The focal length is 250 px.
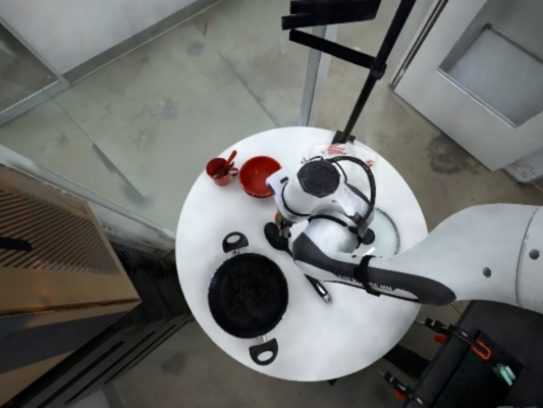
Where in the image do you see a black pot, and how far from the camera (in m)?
(241, 321), 0.815 m

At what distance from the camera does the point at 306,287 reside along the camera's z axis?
0.85m

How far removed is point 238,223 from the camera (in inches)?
36.24

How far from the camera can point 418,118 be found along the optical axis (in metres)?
1.89

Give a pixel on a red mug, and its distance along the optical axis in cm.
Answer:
(212,167), 94.9 cm

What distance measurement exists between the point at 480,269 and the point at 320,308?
63.2 centimetres

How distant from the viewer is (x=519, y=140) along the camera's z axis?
1.49 meters

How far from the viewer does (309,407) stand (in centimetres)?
135.1

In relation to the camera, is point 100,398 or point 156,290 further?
point 100,398

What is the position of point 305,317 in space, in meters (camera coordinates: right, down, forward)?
(0.111, 0.373, 0.818)

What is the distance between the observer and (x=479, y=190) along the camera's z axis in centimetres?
171.0

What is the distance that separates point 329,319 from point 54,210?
2.676 feet

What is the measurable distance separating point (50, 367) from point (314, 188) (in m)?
0.75

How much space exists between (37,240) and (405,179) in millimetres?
1896

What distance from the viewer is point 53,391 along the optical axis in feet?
2.18

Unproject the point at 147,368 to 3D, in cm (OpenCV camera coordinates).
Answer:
(-71.0, 94.1, 142.1)

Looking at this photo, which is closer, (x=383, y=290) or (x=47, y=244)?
(x=383, y=290)

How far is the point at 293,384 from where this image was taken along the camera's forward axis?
1385 mm

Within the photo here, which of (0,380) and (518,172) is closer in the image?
(0,380)
